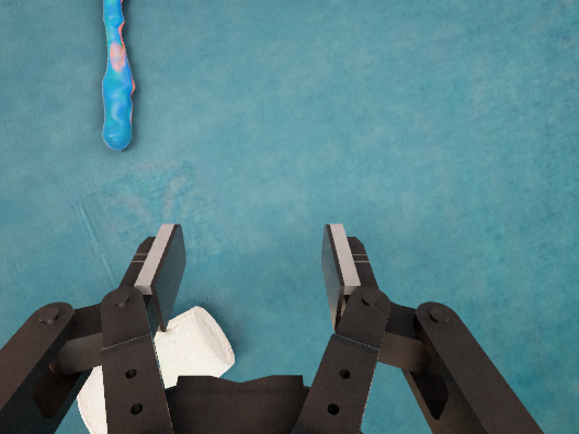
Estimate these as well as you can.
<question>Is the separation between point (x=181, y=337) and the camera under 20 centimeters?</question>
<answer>no</answer>
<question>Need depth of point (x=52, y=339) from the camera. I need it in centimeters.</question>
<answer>9.8 centimeters</answer>
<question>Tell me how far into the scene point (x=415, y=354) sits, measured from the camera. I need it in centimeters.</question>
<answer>11.2 centimeters</answer>
